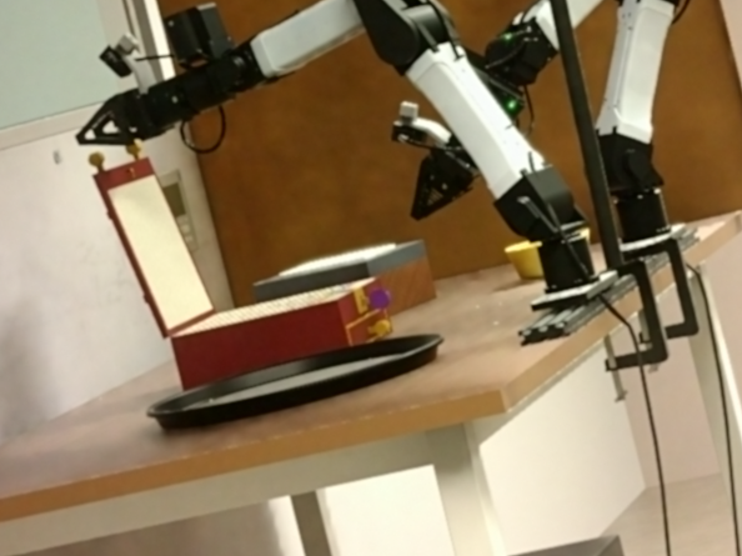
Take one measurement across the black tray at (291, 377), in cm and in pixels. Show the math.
True span ~ 34.2 cm
Edge pixels: (152, 418), (438, 347)
Apparent span = sqrt((438 - 152)**2 + (418 - 347)**2) = 295 px
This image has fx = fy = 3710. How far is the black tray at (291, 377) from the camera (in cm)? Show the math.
Depth = focal length * true span / apparent span = 3710 * 34.2 / 295 = 430.1 cm
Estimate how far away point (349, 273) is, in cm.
511.5
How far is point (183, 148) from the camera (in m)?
5.63
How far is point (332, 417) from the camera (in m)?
4.02
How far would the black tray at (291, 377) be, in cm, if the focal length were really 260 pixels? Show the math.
Depth = focal length * true span / apparent span = 260 * 34.2 / 295 = 30.1 cm
